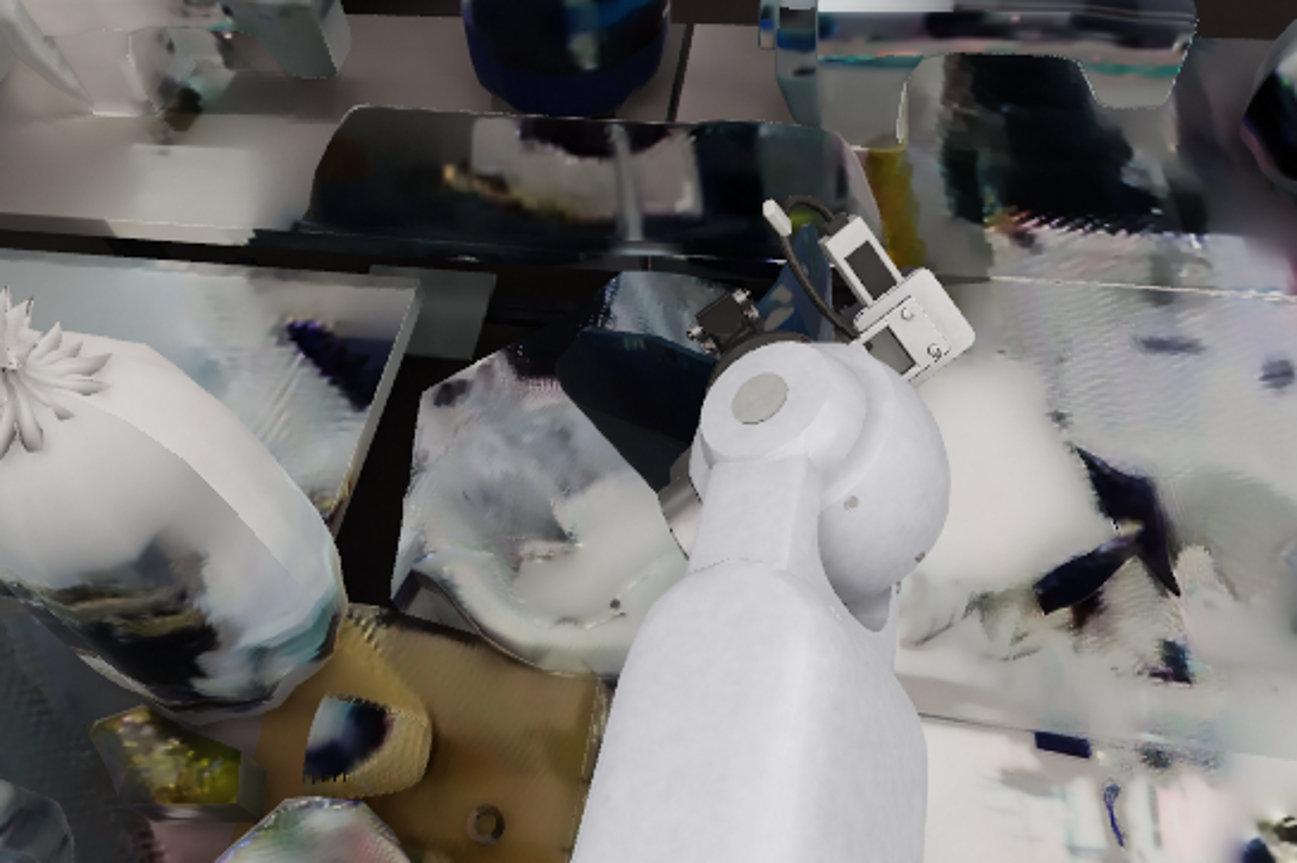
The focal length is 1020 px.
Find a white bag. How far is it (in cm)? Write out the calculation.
Location: (194, 611)
Edge pixels: (16, 595), (214, 398)
Apparent size = √((214 − 16)² + (595 − 398)²) = 279 px
Real size ≈ 23.3 cm
Distance = focal length × real size ÷ apparent size = 1020 × 23.3 ÷ 279 = 85.2 cm
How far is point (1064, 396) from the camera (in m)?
1.148
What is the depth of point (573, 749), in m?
0.943
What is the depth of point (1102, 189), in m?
1.335
